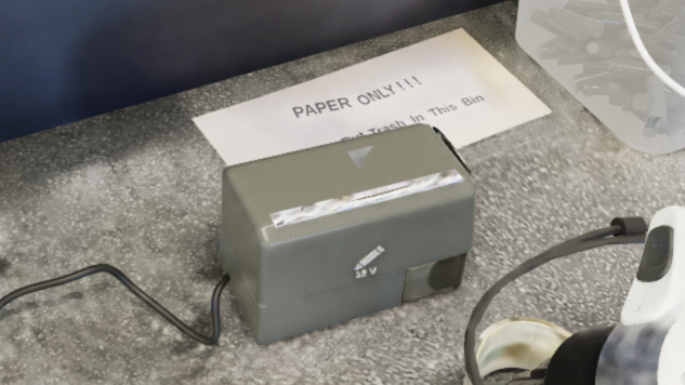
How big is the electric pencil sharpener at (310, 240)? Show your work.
Real span ≈ 18.0 cm
Opposite edges: (219, 261), (476, 203)
Span in the image = √((476 − 219)² + (261 − 203)²) = 263 px
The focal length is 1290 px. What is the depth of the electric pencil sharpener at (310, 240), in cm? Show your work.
Depth = focal length × real span / span in the image = 1290 × 18.0 / 263 = 88.3 cm
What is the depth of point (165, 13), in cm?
99.6
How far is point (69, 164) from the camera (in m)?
0.983
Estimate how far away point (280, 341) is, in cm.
86.3
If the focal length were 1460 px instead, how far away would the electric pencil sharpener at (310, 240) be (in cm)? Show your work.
Depth = focal length × real span / span in the image = 1460 × 18.0 / 263 = 99.9 cm
